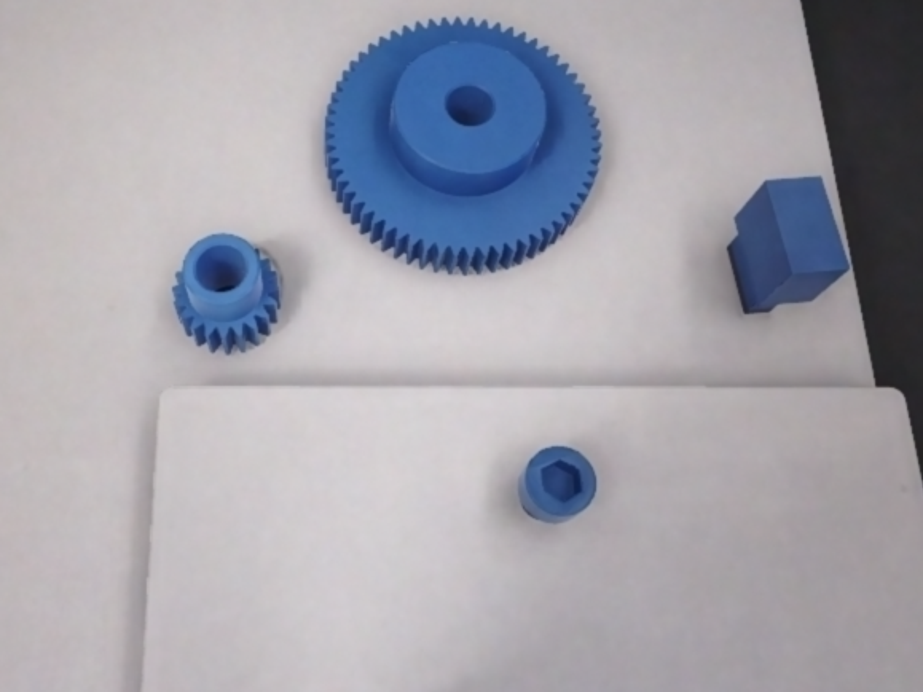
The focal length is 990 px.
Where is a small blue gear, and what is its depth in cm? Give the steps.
Location: (228, 313)
Opposite edges: (175, 300), (278, 287)
Size in the image = sqrt((278 - 175)^2 + (300 - 287)^2) = 104 px
Real size: about 2.2 cm
Depth = focal length * real size / size in the image = 990 * 2.2 / 104 = 20.9 cm
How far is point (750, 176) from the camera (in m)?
0.231
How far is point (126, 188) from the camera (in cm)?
22.7
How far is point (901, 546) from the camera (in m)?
0.189
